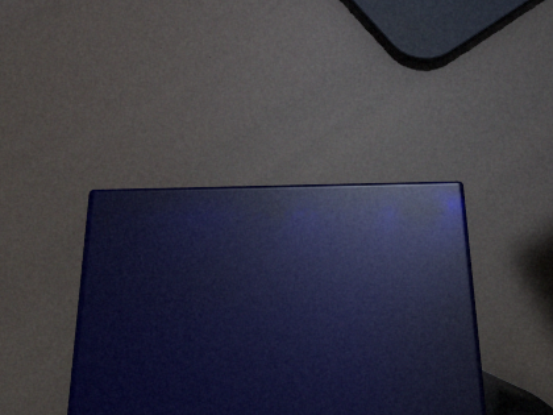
1. Determine whether the spot at pixel <245, 315> or the spot at pixel <23, 48> is closer to the camera.
(A) the spot at pixel <245, 315>
(B) the spot at pixel <23, 48>
A
2. Looking at this photo, what's the depth of the spot at pixel <142, 33>?
(A) 0.253 metres
(B) 0.116 metres
A
3. Estimate the camera's range to the spot at pixel <194, 298>.
(A) 0.116 metres
(B) 0.074 metres
A
4. Tell me the distance from the camera to the spot at pixel <368, 210>.
(A) 0.081 metres
(B) 0.120 metres
B
5. Give me the range from the camera to the spot at pixel <374, 221>.
(A) 0.120 metres
(B) 0.197 metres
A
